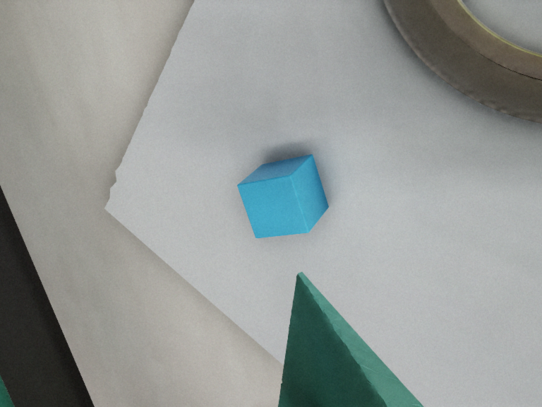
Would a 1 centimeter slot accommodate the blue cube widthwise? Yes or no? no
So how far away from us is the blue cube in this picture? 16.5 centimeters
